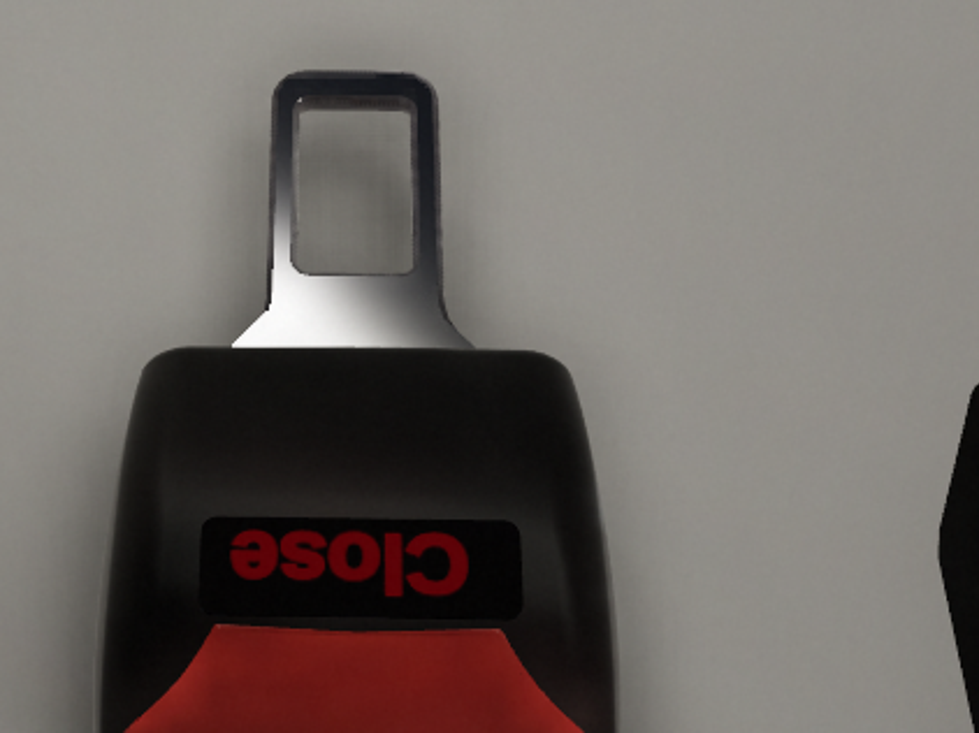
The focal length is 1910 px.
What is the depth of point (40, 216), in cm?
23.6
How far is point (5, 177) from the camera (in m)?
0.240
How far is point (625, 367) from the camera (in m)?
0.223
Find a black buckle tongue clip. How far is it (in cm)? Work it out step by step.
Location: (395, 448)
Endpoints: (132, 401), (579, 401)
Apparent size = 579 − 132 = 447 px
Actual size ≈ 4.5 cm
Depth = focal length × actual size / apparent size = 1910 × 4.5 / 447 = 19.2 cm
